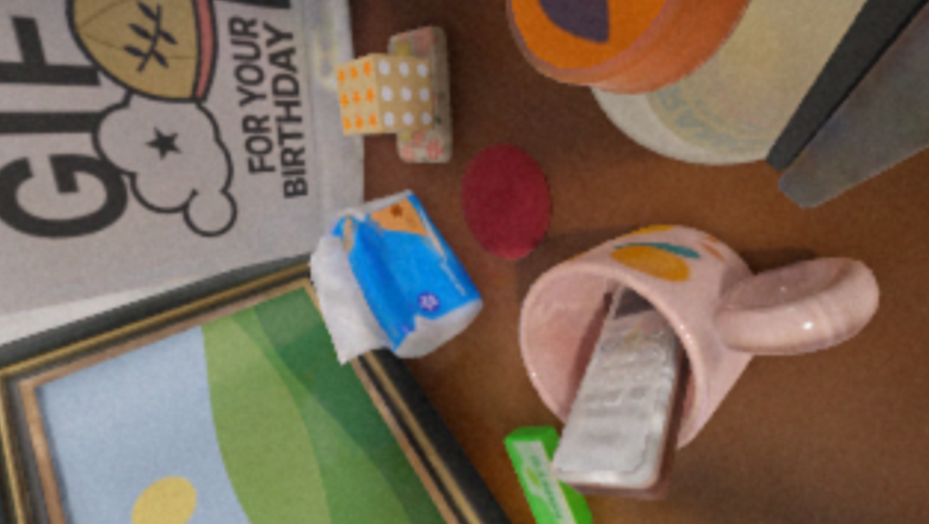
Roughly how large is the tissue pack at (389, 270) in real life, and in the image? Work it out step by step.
Real size ≈ 14.4 cm
Edge pixels: (367, 201), (418, 355)
Size in pixels = sqrt((418 - 367)^2 + (355 - 201)^2) = 162 px
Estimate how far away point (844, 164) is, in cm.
3.4
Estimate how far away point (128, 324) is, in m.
0.454
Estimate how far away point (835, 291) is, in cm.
16.1
